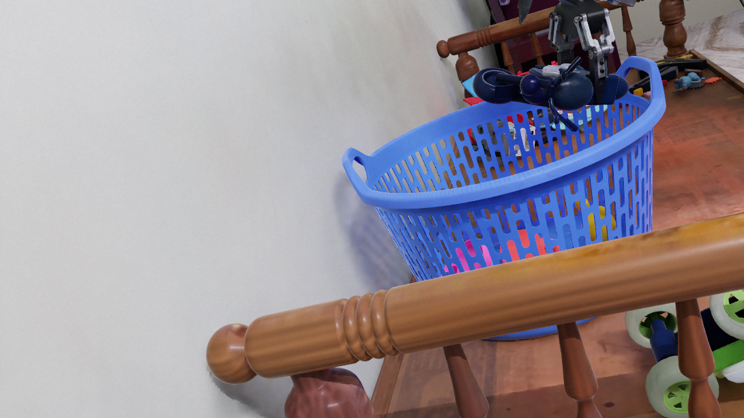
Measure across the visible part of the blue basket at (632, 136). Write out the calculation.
Physical size ≈ 38.3 cm
Edge pixels: (383, 222), (652, 140)
Size in the image = √((652 - 383)² + (222 - 140)²) = 281 px
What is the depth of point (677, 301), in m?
0.519
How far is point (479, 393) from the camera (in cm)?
60.2
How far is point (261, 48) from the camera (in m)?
0.927
